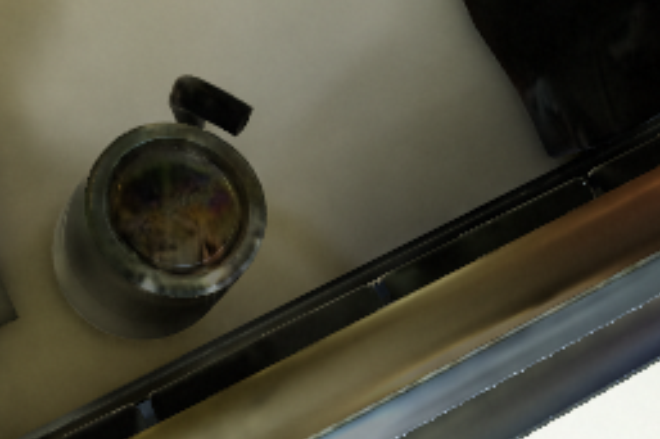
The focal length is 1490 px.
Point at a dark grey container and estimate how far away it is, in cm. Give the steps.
Position in the image: (127, 270)
Endpoints: (104, 149), (235, 280)
Apparent span = sqrt((235 - 104)^2 + (280 - 149)^2) = 185 px
Real span ≈ 12.8 cm
Distance = focal length * real span / apparent span = 1490 * 12.8 / 185 = 103.1 cm
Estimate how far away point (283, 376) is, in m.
0.863
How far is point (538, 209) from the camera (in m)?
0.924
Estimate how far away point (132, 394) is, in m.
1.150
